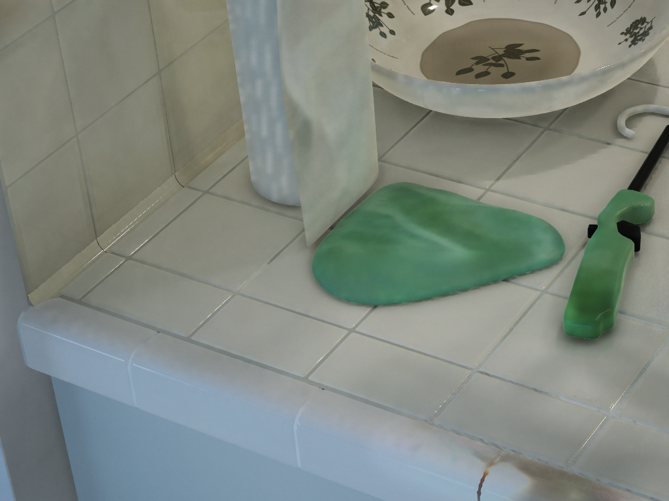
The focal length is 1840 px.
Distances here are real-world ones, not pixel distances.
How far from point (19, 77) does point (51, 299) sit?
7.74 inches

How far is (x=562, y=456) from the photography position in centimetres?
130.6

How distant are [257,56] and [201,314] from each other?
21.7cm

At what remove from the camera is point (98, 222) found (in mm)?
1557

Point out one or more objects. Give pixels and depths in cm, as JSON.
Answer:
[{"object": "paper towel roll", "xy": [317, 64], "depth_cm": 148.8}, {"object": "green utility lighter", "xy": [586, 316], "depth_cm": 140.5}, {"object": "white clothes hanger", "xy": [629, 132], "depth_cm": 163.8}]

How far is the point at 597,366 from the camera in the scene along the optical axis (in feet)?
4.540

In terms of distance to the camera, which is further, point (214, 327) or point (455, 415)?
point (214, 327)

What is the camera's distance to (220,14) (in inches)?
64.22

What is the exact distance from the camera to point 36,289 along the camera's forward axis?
4.946 feet

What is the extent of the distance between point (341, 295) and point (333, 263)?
0.122 ft

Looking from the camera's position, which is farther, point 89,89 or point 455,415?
point 89,89

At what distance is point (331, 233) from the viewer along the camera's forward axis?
1543 mm

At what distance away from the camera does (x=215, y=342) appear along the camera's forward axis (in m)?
1.448

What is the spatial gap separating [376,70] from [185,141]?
18.1 centimetres

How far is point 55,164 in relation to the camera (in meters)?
1.487

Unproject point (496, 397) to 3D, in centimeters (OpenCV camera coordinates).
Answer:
(12.0, 10.9, 136.4)

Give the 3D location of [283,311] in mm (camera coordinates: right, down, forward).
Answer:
(-41, 49, 1473)

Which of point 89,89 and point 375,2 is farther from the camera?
point 375,2
